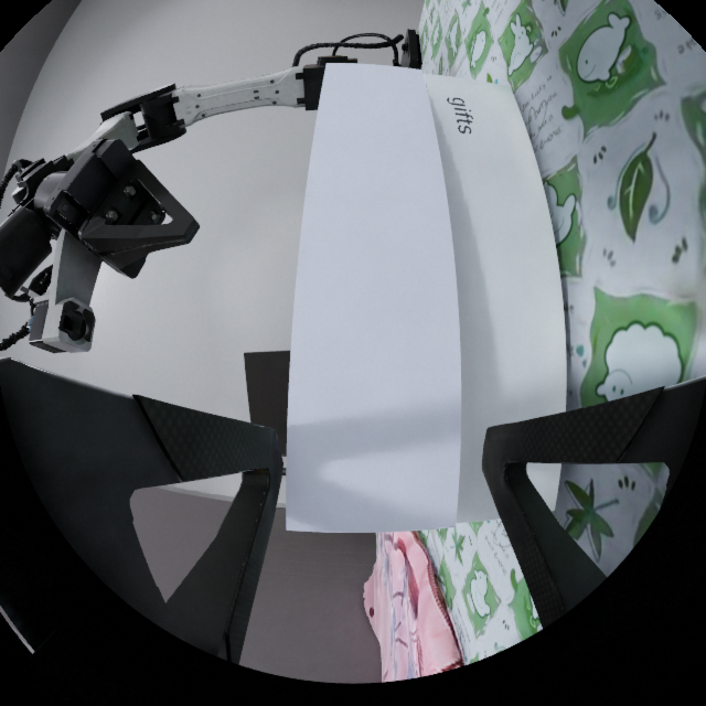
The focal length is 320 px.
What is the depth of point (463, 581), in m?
0.17
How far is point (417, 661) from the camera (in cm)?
16.1
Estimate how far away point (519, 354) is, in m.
0.10
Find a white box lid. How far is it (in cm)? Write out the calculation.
Location: (380, 224)
Edges: (294, 296), (457, 300)
Size in pixels = √((457 - 294)² + (300 - 296)²) = 163 px
Real size ≈ 4.6 cm
Distance = focal length · real size / size in pixels = 320 · 4.6 / 163 = 9.0 cm
